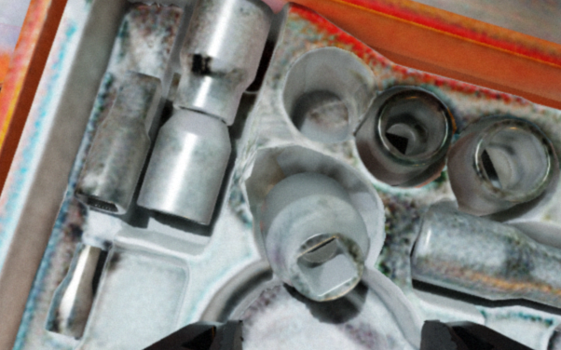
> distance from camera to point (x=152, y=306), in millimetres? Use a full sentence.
The estimated depth of point (x=152, y=306) from the camera is 119 mm.
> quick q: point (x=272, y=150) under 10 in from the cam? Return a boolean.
True
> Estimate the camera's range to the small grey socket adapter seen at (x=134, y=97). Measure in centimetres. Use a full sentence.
From where the picture was taken, the small grey socket adapter seen at (x=134, y=97) is about 12.0 cm away.
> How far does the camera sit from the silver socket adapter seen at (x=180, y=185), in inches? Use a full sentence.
From where the picture was taken, the silver socket adapter seen at (x=180, y=185) is about 4.6 in away.
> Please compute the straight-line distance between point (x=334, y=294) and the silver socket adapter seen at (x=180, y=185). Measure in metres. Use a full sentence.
The Euclidean distance from point (x=334, y=294) to the silver socket adapter seen at (x=180, y=185) measures 0.031 m.
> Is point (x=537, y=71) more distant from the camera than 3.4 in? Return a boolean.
True
